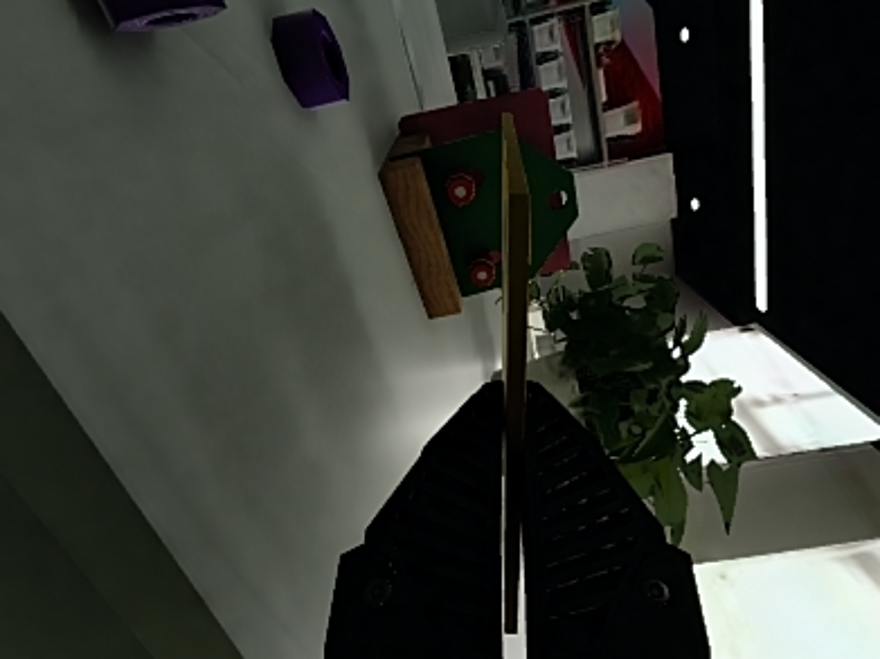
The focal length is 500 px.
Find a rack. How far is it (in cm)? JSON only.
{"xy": [412, 190], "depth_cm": 36.2}
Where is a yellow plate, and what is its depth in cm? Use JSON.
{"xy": [516, 302], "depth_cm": 9.2}
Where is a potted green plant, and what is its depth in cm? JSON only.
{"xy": [615, 356], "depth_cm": 66.4}
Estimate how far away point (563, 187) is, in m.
0.41
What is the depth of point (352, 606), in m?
0.08
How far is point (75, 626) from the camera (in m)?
0.14
